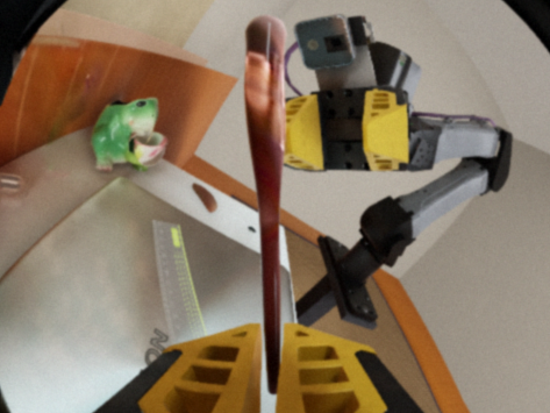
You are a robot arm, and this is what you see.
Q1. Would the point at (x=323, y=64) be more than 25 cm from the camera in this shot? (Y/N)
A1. N

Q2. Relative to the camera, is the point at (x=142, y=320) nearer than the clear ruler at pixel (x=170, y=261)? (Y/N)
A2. Y

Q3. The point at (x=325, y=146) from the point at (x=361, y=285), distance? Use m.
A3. About 0.298 m

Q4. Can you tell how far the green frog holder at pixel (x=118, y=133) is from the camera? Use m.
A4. About 0.258 m

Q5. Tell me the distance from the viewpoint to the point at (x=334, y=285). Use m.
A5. About 0.384 m

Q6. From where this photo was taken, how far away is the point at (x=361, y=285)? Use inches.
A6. About 15.7 in

